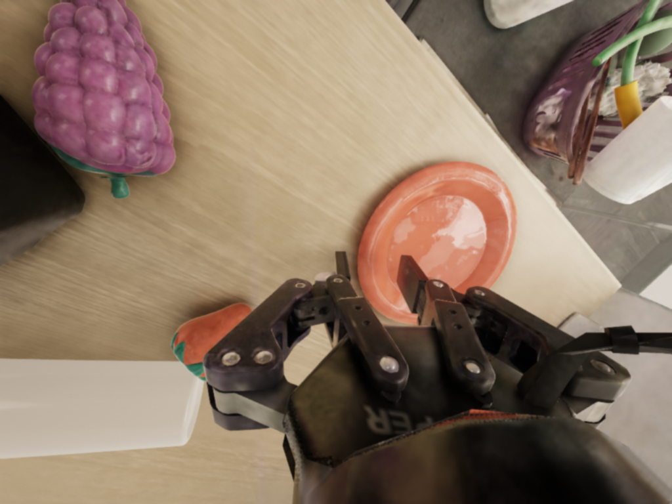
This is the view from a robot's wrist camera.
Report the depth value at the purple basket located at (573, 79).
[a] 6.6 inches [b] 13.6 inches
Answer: b
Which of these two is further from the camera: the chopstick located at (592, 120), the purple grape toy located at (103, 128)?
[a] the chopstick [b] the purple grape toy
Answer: a
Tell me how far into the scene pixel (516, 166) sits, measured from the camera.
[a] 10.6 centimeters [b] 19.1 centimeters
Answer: b
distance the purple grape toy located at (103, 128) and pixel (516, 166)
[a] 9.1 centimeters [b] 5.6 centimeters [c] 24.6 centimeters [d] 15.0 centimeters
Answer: c
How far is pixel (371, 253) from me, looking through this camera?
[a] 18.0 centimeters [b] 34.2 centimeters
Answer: a
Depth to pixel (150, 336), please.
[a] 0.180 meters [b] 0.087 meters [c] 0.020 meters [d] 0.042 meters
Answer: a
